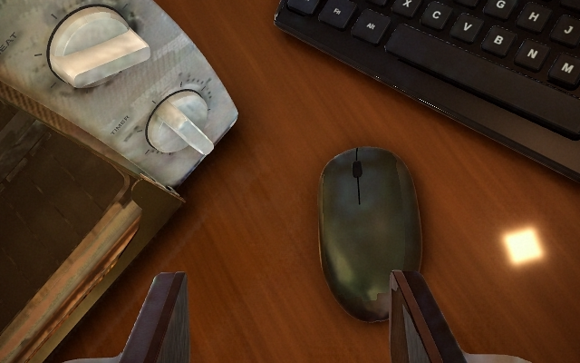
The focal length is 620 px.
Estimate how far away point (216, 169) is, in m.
0.384
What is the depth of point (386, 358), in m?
0.316
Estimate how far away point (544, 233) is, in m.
0.311
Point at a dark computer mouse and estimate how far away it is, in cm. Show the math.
Location: (372, 210)
Endpoints: (370, 147), (370, 322)
Size in pixels = 322 − 147 = 175 px
True size ≈ 9.2 cm
Distance from the camera = focal length × true size / size in pixels = 620 × 9.2 / 175 = 32.6 cm
